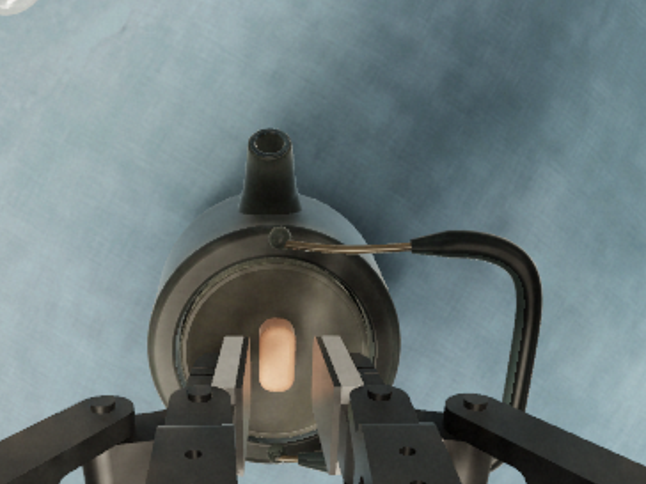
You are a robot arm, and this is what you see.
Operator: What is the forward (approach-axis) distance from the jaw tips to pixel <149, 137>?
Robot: 8.8cm
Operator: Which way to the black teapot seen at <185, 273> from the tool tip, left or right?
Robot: left
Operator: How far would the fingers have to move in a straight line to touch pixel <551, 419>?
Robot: 18.0cm
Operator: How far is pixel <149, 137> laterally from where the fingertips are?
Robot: left 5.1cm
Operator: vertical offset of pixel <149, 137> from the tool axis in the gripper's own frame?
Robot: up 6.7cm
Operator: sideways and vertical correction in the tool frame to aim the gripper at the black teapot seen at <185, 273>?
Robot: left 2.8cm, up 2.4cm
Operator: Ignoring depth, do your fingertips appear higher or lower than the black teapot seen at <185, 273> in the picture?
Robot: lower
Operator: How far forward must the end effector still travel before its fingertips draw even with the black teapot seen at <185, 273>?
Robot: 2.0cm
